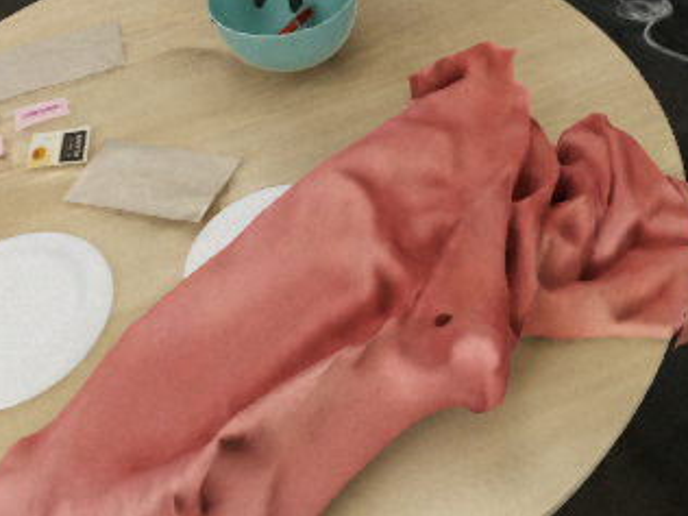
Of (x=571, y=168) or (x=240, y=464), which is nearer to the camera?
(x=240, y=464)

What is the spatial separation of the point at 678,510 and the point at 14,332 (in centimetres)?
109.0

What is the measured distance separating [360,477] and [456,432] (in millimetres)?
79

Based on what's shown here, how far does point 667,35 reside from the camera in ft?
5.870

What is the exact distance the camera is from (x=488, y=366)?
37.9 centimetres

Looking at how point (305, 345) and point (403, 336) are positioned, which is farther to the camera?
point (305, 345)

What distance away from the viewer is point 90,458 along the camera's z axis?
409 mm

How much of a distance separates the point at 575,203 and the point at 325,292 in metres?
0.213

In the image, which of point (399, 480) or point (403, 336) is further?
point (399, 480)

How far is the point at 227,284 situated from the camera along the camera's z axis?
0.483 metres

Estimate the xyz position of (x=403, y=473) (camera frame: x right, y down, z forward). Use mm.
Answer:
(45, 159, 424)

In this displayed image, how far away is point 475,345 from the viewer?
1.268 feet

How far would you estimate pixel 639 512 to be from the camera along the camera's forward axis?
1026 mm

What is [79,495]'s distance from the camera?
385 millimetres

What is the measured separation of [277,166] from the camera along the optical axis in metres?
0.628

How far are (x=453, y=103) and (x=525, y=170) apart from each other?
10.5 centimetres

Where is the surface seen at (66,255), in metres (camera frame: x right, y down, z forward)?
(-0.264, 0.000, 0.582)

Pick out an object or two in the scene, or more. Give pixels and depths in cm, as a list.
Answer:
- small tea bag [59,146]: 67.9 cm
- white plate [20,299]: 55.0 cm
- red cloth [369,314]: 44.2 cm
